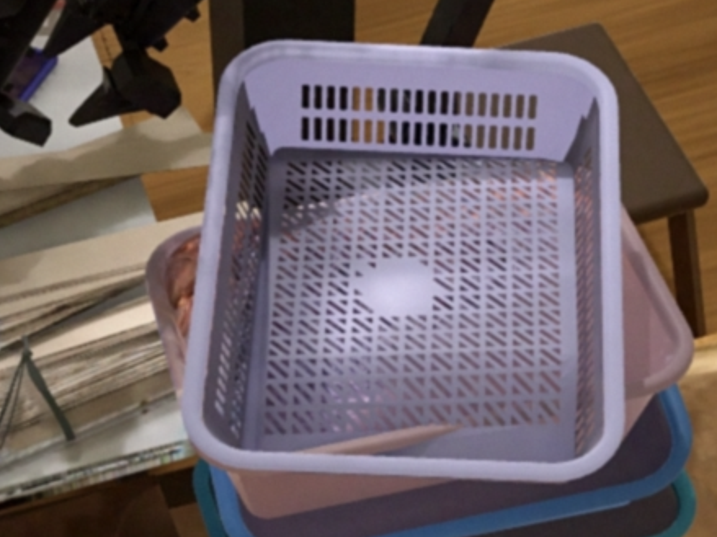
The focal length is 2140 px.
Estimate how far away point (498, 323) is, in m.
1.848
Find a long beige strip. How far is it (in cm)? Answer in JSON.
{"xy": [90, 168], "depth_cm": 219.1}
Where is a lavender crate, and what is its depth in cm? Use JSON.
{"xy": [570, 100], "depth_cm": 189.9}
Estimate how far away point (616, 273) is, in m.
1.753
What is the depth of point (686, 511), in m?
2.005
